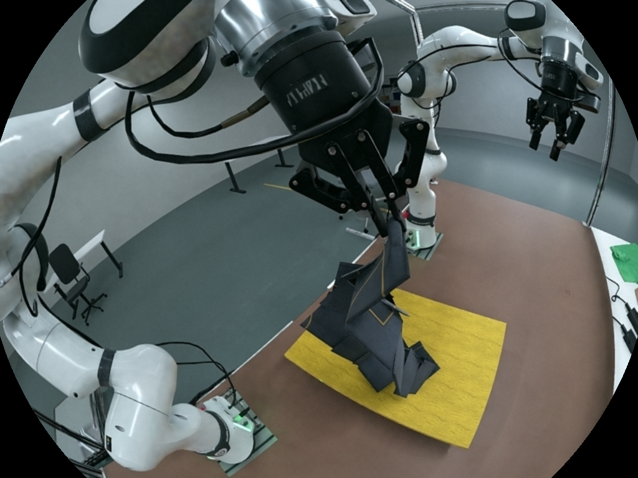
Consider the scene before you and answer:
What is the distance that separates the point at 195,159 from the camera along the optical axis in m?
0.11

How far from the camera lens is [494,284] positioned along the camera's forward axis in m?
0.67

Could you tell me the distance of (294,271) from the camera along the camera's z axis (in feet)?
7.00

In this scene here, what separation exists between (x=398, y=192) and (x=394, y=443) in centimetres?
58.9

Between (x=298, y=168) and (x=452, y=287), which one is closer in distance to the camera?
(x=298, y=168)

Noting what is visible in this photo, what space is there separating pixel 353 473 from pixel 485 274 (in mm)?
807

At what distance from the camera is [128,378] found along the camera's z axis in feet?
0.75

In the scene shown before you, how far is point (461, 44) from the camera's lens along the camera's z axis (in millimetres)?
323

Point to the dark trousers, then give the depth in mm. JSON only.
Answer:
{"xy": [367, 332], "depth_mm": 232}

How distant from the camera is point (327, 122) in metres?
0.12

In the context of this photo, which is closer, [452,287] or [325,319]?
[325,319]

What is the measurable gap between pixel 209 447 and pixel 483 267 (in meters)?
1.05

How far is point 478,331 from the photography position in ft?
1.59

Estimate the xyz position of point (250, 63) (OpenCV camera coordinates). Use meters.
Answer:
(-0.048, -0.124, 0.124)

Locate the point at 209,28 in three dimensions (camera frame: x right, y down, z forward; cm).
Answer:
(-8.3, -15.9, 10.7)

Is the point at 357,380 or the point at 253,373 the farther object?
the point at 253,373

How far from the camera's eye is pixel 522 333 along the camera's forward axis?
0.49 metres
